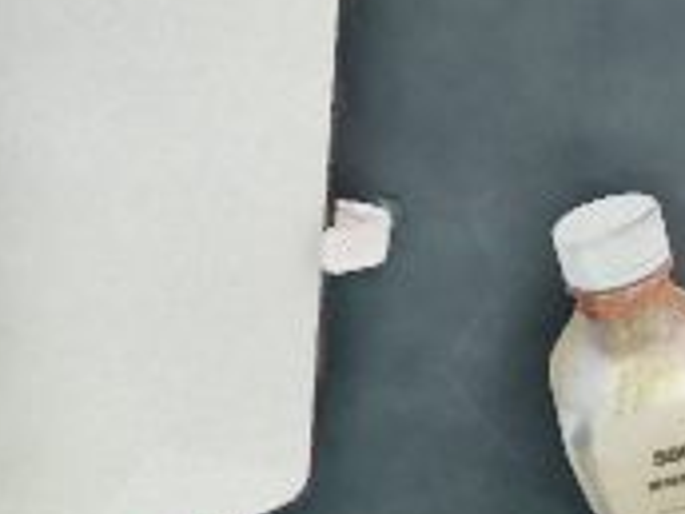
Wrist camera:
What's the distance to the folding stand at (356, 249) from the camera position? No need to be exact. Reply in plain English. In this image, the depth of the folding stand at (356, 249) is roughly 21 cm.
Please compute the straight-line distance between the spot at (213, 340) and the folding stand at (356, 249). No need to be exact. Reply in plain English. Measured point to point, the spot at (213, 340) and the folding stand at (356, 249) are 5 cm apart.
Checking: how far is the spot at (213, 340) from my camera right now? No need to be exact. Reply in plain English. From the lens, the spot at (213, 340) is about 20 cm away.
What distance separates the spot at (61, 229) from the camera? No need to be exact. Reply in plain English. The spot at (61, 229) lies at roughly 17 cm from the camera.
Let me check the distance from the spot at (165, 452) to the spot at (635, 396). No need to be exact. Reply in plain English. distance from the spot at (165, 452) to the spot at (635, 396) is roughly 13 cm
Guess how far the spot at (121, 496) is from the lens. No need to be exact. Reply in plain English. As far as I can tell, the spot at (121, 496) is 21 cm from the camera.
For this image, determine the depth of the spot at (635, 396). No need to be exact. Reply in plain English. From where the picture was taken, the spot at (635, 396) is about 19 cm away.
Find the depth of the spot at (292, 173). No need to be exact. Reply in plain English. Seen from the camera, the spot at (292, 173) lies at a depth of 20 cm.
